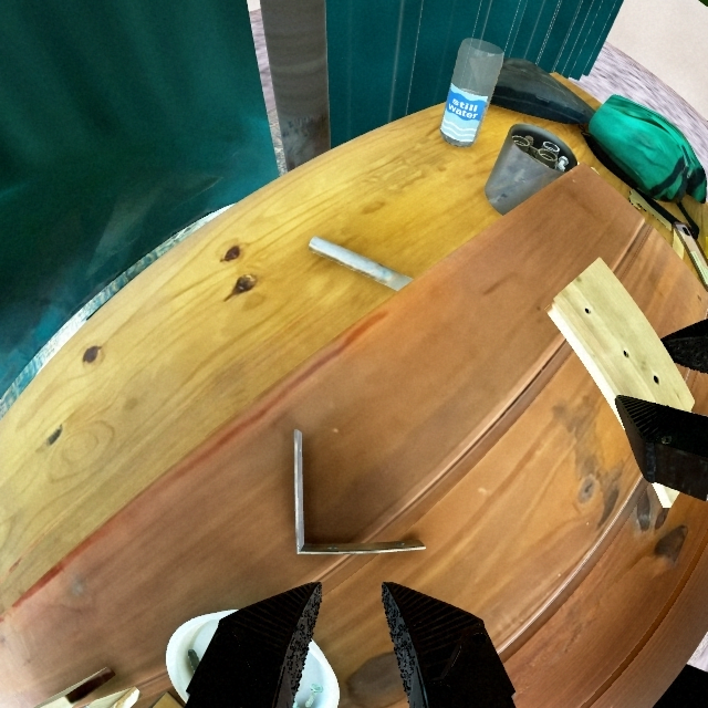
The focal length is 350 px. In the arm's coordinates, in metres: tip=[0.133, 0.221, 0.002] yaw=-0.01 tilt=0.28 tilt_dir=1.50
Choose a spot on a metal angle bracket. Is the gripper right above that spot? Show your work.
Metal angle bracket: pixel (300, 538)
Spot straight below the gripper: (351, 564)
Error right in the picture ≈ -0.026 m
Error up in the picture ≈ 0.019 m
Picture right, in the arm's axes = (cos(yaw), sin(yaw)) = (cos(-0.01), sin(-0.01)) = (1.000, -0.010)
Picture up, in the arm's axes = (-sin(yaw), cos(yaw)) = (0.010, 1.000)
Move = error right · picture right + error up · picture up = -0.026 · (1.000, -0.010) + 0.019 · (0.010, 1.000) = (-0.026, 0.019) m
Target = tip + move = (0.133, 0.221) + (-0.026, 0.019) = (0.107, 0.240) m
Length of the move = √((-0.026)² + 0.019²) = 0.032 m
Lined up (within 0.02 m)? 0.032 ≥ 0.02, so no
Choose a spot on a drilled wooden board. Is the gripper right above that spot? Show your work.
Drilled wooden board: pixel (603, 384)
Spot straight below the gripper: (351, 564)
Error right in the picture ≈ 0.143 m
Error up in the picture ≈ 0.092 m
Picture right, in the arm's axes = (cos(yaw), sin(yaw)) = (cos(-0.01), sin(-0.01)) = (1.000, -0.010)
Picture up, in the arm's axes = (-sin(yaw), cos(yaw)) = (0.010, 1.000)
Move = error right · picture right + error up · picture up = 0.143 · (1.000, -0.010) + 0.092 · (0.010, 1.000) = (0.144, 0.091) m
Target = tip + move = (0.133, 0.221) + (0.144, 0.091) = (0.277, 0.312) m
Length of the move = √(0.144² + 0.091²) = 0.170 m
Lined up (within 0.02 m)? 0.170 ≥ 0.02, so no
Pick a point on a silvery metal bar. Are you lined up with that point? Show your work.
Silvery metal bar: pixel (321, 248)
Spot straight below the gripper: (351, 564)
Error right in the picture ≈ -0.035 m
Error up in the picture ≈ 0.309 m
Picture right, in the arm's axes = (cos(yaw), sin(yaw)) = (cos(-0.01), sin(-0.01)) = (1.000, -0.010)
Picture up, in the arm's axes = (-sin(yaw), cos(yaw)) = (0.010, 1.000)
Move = error right · picture right + error up · picture up = -0.035 · (1.000, -0.010) + 0.309 · (0.010, 1.000) = (-0.032, 0.309) m
Target = tip + move = (0.133, 0.221) + (-0.032, 0.309) = (0.101, 0.530) m
Length of the move = √((-0.032)² + 0.309²) = 0.311 m
Lined up (within 0.02 m)? 0.311 ≥ 0.02, so no
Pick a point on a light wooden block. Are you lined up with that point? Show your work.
Light wooden block: pixel (593, 306)
Spot straight below the gripper: (351, 564)
Error right in the picture ≈ 0.139 m
Error up in the picture ≈ 0.136 m
Picture right, in the arm's axes = (cos(yaw), sin(yaw)) = (cos(-0.01), sin(-0.01)) = (1.000, -0.010)
Picture up, in the arm's axes = (-sin(yaw), cos(yaw)) = (0.010, 1.000)
Move = error right · picture right + error up · picture up = 0.139 · (1.000, -0.010) + 0.136 · (0.010, 1.000) = (0.140, 0.135) m
Target = tip + move = (0.133, 0.221) + (0.140, 0.135) = (0.273, 0.356) m
Length of the move = √(0.140² + 0.135²) = 0.194 m
Lined up (within 0.02 m)? 0.194 ≥ 0.02, so no
